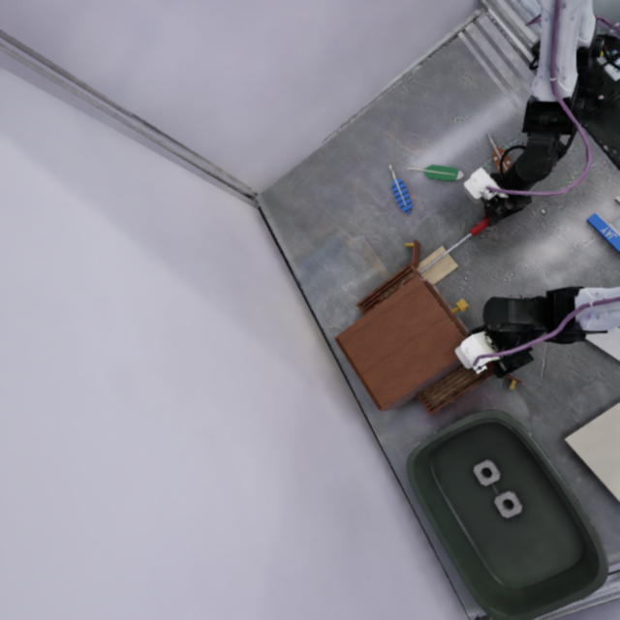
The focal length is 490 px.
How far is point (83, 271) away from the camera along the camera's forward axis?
690mm

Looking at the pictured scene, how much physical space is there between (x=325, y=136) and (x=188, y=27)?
50.8cm

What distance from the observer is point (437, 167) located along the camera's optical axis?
3.693 ft

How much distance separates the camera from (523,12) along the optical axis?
109.4 cm

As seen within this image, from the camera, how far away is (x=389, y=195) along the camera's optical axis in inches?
46.23

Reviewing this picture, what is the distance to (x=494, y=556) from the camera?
973 mm

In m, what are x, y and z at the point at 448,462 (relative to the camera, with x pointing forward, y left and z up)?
(1.035, -0.290, -0.320)

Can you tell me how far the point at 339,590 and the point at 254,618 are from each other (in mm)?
210

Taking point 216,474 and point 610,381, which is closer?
point 216,474

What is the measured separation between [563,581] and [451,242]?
686 mm

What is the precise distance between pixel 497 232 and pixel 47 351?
0.879 metres

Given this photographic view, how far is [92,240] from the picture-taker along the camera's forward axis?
2.441 feet

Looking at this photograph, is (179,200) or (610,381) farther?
(179,200)

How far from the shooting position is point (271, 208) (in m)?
1.322

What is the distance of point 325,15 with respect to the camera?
1000mm

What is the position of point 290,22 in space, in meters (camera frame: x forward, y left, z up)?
(0.975, 0.039, 0.568)

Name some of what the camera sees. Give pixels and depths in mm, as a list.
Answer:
- octagonal block [504, 495]: 964 mm
- blue feather [399, 188]: 1160 mm
- green feather [449, 175]: 1111 mm
- cabinet [408, 326]: 996 mm
- dark green bin [562, 558]: 922 mm

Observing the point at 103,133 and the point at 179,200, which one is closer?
the point at 103,133
